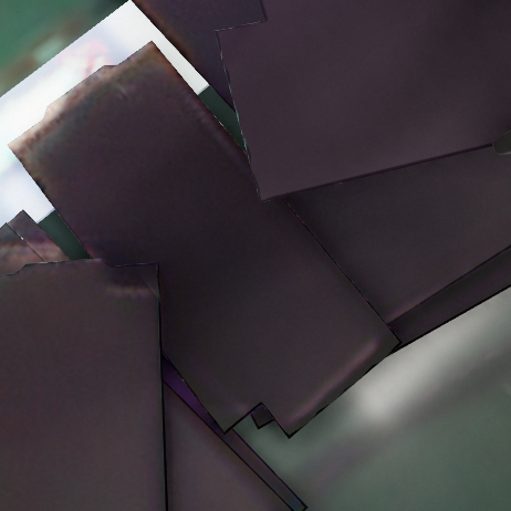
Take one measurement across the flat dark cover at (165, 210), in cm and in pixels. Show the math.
True span ≈ 14.2 cm
Edges: (67, 91), (328, 406)
Span in the image = √((328 − 67)² + (406 − 91)²) = 409 px
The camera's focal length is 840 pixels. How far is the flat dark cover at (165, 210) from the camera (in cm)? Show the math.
Depth = focal length × true span / span in the image = 840 × 14.2 / 409 = 29.2 cm
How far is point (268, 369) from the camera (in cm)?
27.6
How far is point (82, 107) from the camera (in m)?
0.301
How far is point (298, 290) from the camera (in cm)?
28.3
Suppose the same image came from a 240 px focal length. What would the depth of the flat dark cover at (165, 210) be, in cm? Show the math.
Depth = focal length × true span / span in the image = 240 × 14.2 / 409 = 8.3 cm
